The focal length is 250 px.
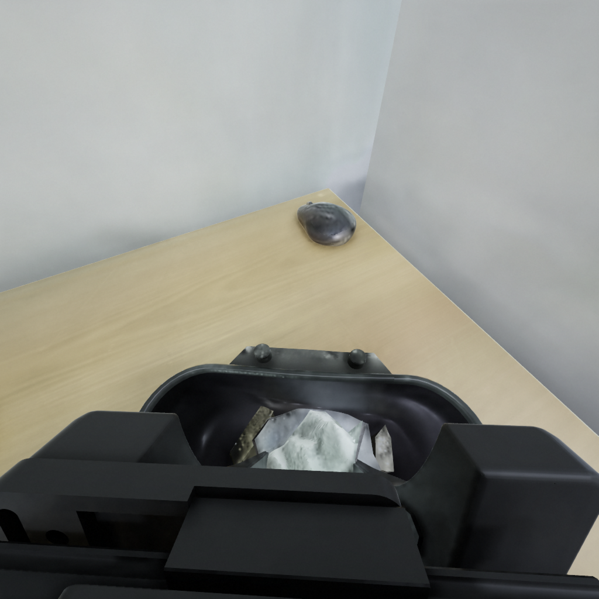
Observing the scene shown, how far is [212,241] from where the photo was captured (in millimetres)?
464

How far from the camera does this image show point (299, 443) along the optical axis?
0.135 m

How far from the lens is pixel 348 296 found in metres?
0.382

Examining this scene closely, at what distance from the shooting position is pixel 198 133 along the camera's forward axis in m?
0.454

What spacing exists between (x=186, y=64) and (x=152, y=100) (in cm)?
7.8

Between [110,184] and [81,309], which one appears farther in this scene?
[110,184]

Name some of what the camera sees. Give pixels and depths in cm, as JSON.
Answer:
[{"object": "dark computer mouse", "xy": [338, 229], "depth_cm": 43.2}]

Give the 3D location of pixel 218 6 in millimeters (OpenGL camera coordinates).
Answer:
(-117, 422, -356)

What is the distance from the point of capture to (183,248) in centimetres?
45.4

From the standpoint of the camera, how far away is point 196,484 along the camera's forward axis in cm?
3.5

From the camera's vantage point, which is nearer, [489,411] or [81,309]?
[489,411]

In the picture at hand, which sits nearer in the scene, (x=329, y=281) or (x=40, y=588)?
(x=40, y=588)

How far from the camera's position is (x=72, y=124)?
14.69 inches

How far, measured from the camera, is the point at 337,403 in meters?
0.186

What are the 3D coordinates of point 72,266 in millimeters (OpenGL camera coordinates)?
(-478, 70, -520)

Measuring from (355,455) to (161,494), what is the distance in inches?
4.19

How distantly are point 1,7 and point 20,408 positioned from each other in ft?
1.524

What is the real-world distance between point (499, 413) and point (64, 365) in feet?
1.789
